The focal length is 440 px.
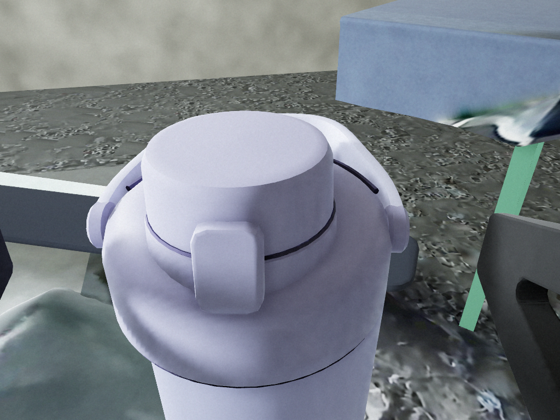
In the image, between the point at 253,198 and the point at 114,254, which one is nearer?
the point at 253,198

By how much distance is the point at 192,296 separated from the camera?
0.080m

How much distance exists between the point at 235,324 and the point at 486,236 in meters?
0.053

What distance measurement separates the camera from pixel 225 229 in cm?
7.0

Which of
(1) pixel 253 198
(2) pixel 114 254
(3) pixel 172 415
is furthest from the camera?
(3) pixel 172 415

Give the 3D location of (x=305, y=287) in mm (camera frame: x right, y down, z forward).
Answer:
(5, 14, 82)

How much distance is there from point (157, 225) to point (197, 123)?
0.079 feet

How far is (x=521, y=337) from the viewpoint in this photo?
7.6 cm

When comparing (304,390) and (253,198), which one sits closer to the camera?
(253,198)

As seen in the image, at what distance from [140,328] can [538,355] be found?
0.072 metres

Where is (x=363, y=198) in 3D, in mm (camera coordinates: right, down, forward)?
(20, -3, 105)

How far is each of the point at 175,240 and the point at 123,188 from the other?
44mm

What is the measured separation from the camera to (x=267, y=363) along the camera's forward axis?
8.5 cm

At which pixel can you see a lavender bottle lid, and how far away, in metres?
(249,251), 0.071 metres

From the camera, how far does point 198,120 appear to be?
0.305 ft

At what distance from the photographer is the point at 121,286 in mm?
88

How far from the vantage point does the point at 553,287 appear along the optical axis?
6.7 centimetres

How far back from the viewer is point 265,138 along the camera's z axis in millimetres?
84
